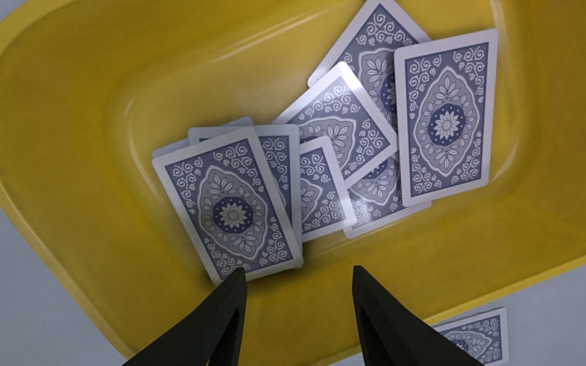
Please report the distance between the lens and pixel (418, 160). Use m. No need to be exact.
Around 0.15 m.
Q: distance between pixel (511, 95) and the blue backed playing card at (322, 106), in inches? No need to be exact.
Looks like 4 in.
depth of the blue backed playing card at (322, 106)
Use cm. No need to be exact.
Roughly 14 cm from the viewpoint.
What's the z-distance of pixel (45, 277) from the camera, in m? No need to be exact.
0.16 m.
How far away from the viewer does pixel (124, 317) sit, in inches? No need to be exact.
The depth is 4 in.
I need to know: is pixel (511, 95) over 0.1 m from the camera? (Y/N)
Y
